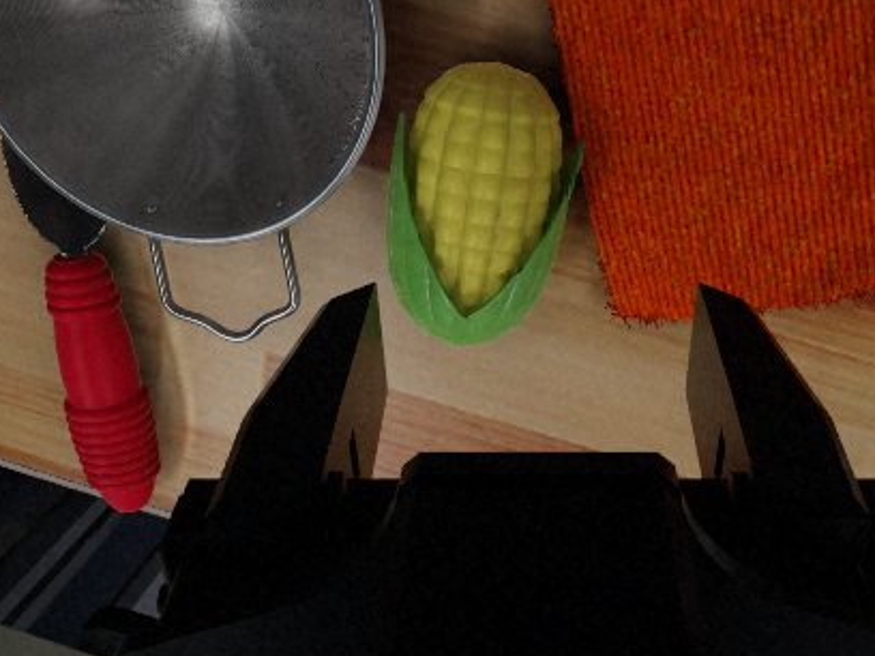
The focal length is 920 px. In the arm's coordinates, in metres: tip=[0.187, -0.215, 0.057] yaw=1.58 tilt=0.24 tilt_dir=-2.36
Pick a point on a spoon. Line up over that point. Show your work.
Spoon: at (127, 421)
Going straight down, the gripper lands at: (584, 211)
Error right in the picture ~ -0.127 m
Error up in the picture ~ -0.064 m
Picture right, in the arm's axes = (cos(yaw), sin(yaw)) = (cos(1.58), sin(1.58)) = (-0.009, 1.000)
Picture up, in the arm's axes = (-sin(yaw), cos(yaw)) = (-1.000, -0.009)
Move = error right * picture right + error up * picture up = -0.127 * (-0.009, 1.000) + (-0.064) * (-1.000, -0.009) = (0.065, -0.126) m
Goal = tip + move = (0.187, -0.215) + (0.065, -0.126) = (0.252, -0.341) m
Distance to move = sqrt(0.065**2 + (-0.126)**2) = 0.142 m
Lined up before the move (within 0.02 m)? 0.142 >= 0.02, so no
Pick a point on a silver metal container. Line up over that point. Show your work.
Silver metal container: at (91, 26)
Going straight down, the gripper lands at: (584, 211)
Error right in the picture ~ -0.121 m
Error up in the picture ~ 0.045 m
Picture right, in the arm's axes = (cos(yaw), sin(yaw)) = (cos(1.58), sin(1.58)) = (-0.009, 1.000)
Picture up, in the arm's axes = (-sin(yaw), cos(yaw)) = (-1.000, -0.009)
Move = error right * picture right + error up * picture up = -0.121 * (-0.009, 1.000) + 0.045 * (-1.000, -0.009) = (-0.044, -0.121) m
Goal = tip + move = (0.187, -0.215) + (-0.044, -0.121) = (0.143, -0.336) m
Distance to move = sqrt((-0.044)**2 + (-0.121)**2) = 0.129 m
Lined up before the move (within 0.02 m)? 0.129 >= 0.02, so no
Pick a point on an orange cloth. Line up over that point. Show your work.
Orange cloth: at (841, 78)
Going straight down, the gripper lands at: (584, 211)
Error right in the picture ~ 0.056 m
Error up in the picture ~ 0.038 m
Picture right, in the arm's axes = (cos(yaw), sin(yaw)) = (cos(1.58), sin(1.58)) = (-0.009, 1.000)
Picture up, in the arm's axes = (-sin(yaw), cos(yaw)) = (-1.000, -0.009)
Move = error right * picture right + error up * picture up = 0.056 * (-0.009, 1.000) + 0.038 * (-1.000, -0.009) = (-0.039, 0.056) m
Goal = tip + move = (0.187, -0.215) + (-0.039, 0.056) = (0.148, -0.159) m
Distance to move = sqrt((-0.039)**2 + 0.056**2) = 0.068 m
Lined up before the move (within 0.02 m)? 0.068 >= 0.02, so no
